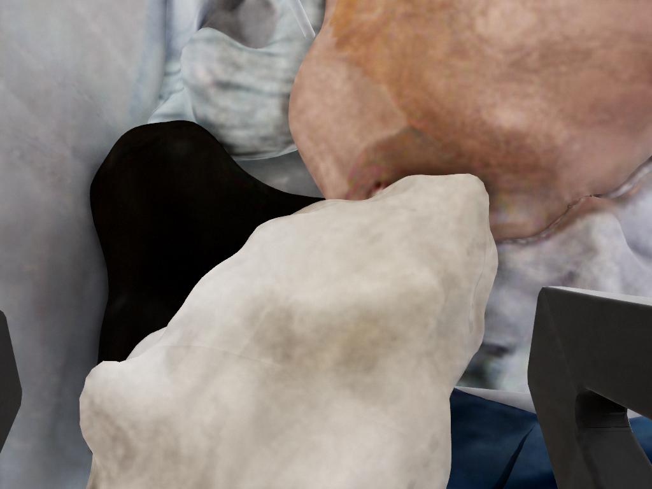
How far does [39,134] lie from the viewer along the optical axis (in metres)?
0.239

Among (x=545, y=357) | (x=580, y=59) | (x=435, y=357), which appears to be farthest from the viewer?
(x=580, y=59)

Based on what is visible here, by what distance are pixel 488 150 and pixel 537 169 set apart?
18 mm

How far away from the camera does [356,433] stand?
12.7 cm

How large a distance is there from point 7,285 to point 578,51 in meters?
0.222

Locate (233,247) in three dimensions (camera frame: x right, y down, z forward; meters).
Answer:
(-0.040, 0.001, 0.259)

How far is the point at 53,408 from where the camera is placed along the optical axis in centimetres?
24.8

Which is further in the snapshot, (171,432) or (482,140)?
(482,140)

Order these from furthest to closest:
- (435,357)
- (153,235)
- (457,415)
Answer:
(153,235), (457,415), (435,357)

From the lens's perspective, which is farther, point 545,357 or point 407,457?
point 407,457

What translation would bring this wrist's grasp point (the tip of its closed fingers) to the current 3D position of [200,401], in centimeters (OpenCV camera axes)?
(-1.8, 1.8, 4.0)

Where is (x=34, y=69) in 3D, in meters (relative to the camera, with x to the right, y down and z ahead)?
(-0.114, -0.069, 0.236)

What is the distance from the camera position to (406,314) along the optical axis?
0.458ft

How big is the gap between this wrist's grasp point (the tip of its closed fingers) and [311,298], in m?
0.051

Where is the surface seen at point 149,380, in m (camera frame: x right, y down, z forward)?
(-0.037, 0.029, 0.127)

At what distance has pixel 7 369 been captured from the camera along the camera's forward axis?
0.257 ft

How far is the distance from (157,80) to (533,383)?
0.906 ft

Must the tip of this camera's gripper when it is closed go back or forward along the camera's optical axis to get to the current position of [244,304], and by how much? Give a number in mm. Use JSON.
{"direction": "forward", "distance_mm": 56}

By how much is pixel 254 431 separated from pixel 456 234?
0.079 meters

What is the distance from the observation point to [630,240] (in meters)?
0.217

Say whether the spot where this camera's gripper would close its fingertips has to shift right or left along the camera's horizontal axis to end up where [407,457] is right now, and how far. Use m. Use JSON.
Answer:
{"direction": "right", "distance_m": 0.024}

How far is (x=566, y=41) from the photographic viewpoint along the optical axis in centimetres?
20.8

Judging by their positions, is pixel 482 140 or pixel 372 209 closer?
pixel 372 209

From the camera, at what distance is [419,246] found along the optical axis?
0.513ft

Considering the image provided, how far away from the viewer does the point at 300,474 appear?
0.118m

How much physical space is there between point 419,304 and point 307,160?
4.80 inches

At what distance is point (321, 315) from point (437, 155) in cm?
9.3
